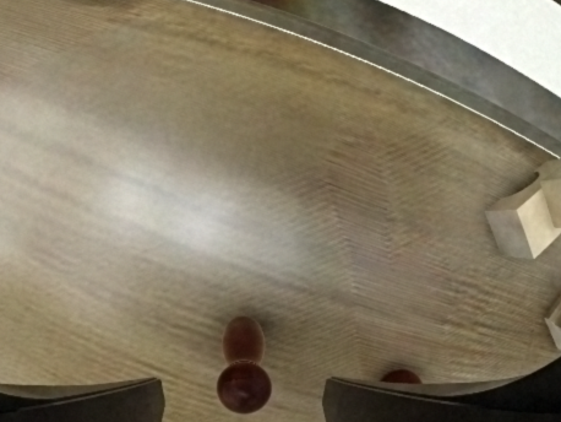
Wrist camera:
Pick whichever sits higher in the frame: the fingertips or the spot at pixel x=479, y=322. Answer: The spot at pixel x=479, y=322
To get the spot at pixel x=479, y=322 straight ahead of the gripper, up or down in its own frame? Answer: down
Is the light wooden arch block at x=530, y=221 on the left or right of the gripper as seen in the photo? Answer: right
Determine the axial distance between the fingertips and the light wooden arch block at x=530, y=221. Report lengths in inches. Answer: 2.4
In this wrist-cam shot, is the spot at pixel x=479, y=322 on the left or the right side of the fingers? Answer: right
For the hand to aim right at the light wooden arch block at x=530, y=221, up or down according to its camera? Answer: up
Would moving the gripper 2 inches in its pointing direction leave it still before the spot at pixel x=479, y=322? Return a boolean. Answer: True
